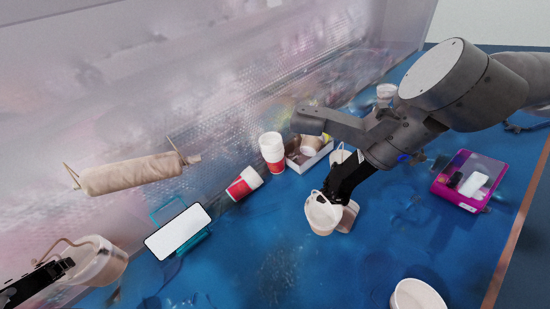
[request] Let me know whether the container seen at 322,220 is farther from the camera than 700 mm. Write 1 for yes and 0 for no.
[reply] 0
[request] nearer the camera? point 259,163 or the smartphone seen at 195,216
[reply] It looks like the smartphone seen at 195,216 is nearer.
[request] I'd like the distance from the camera to the beige cylinder seen at 111,174.
[reply] Close to 320 mm.
[request] Compared to point 385,112, how much farther from the lens is point 346,226?
[reply] 191 mm, approximately.
[request] Between point 149,169 and point 468,203, which is nearer the lens?
[reply] Point 149,169 is in front.
[request] Depth check: which is nearer the camera, point 32,292 or point 533,90?
[reply] Pretty sure it's point 533,90.
[request] In three-dimensional space, how far apart are the beige cylinder seen at 111,174 and the smartphone seen at 195,216?
[reply] I'd say 237 mm.
